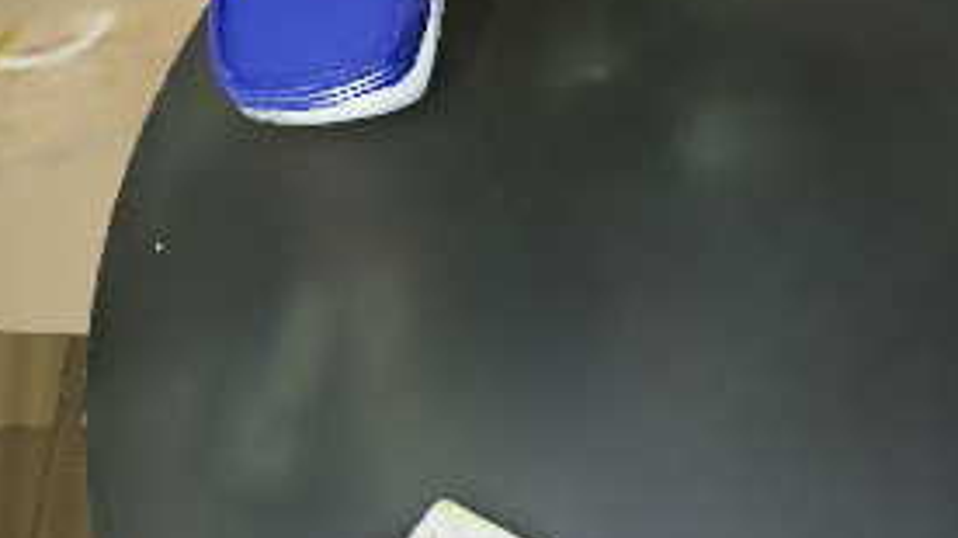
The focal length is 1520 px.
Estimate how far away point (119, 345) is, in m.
1.203
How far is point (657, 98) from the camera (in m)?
1.108
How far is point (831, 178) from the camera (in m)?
1.028
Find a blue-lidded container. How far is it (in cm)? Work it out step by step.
Pixel: (282, 22)
Opposite edges: (209, 0), (433, 0)
Span in pixels = 433 - 209 = 224 px
True span: about 18.1 cm
Distance from the camera = focal length * true span / span in pixels = 1520 * 18.1 / 224 = 122.8 cm
